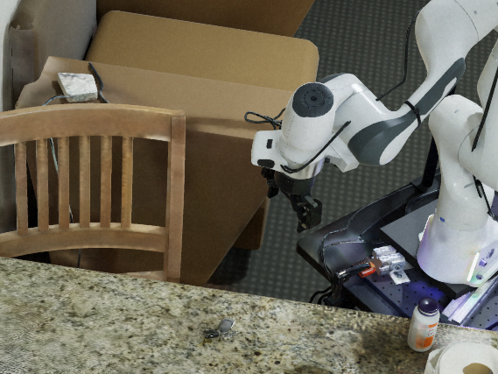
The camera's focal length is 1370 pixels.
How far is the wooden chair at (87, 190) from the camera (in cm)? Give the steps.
Physical span ≈ 36.0 cm
Edge pixels: (15, 188), (183, 194)
Span in pixels = √((183 - 15)² + (194 - 188)²) = 168 px
Depth = focal length · physical span / span in pixels = 1370 · 36.0 / 168 = 293.6 cm
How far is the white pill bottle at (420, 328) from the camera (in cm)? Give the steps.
Physical span ≈ 5.0 cm
Edge pixels: (409, 326), (435, 332)
Span in pixels = √((435 - 409)² + (332 - 326)²) = 27 px
Depth = focal length · physical span / span in pixels = 1370 · 5.0 / 27 = 253.7 cm
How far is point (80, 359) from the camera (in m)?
2.45
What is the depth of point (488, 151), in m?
2.66
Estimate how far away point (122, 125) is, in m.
2.90
